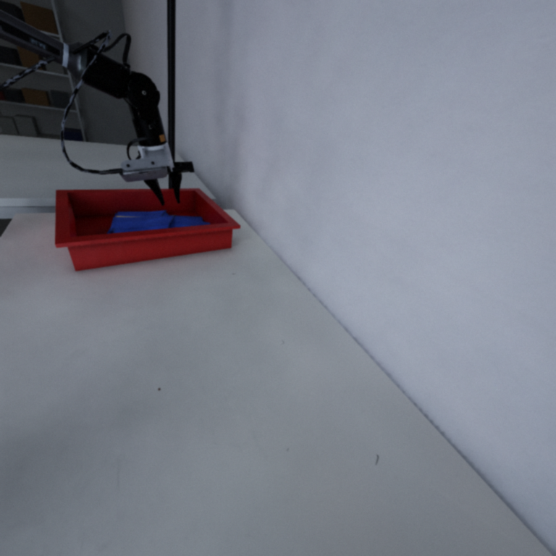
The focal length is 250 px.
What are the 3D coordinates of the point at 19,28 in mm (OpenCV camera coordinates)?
(-373, -360, 367)

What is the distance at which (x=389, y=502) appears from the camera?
27.7 centimetres

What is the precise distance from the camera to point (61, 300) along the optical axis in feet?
1.43

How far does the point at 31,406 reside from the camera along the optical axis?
296mm

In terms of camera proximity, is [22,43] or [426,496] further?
[22,43]

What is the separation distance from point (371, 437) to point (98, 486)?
31.0cm

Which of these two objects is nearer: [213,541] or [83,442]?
[213,541]

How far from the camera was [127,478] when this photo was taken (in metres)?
0.26

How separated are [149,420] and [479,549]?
1.236ft

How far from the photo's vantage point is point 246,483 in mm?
270

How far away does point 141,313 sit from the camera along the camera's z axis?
1.449ft

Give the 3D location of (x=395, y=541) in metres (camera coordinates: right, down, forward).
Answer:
(0.117, 0.262, 0.252)

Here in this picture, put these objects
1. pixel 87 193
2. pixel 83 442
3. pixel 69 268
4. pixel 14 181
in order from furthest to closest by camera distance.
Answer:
pixel 14 181, pixel 87 193, pixel 69 268, pixel 83 442

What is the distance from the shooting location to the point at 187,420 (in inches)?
12.25

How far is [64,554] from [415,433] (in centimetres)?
39.0

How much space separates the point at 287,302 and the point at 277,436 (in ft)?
0.87

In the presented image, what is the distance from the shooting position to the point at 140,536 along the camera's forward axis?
226mm
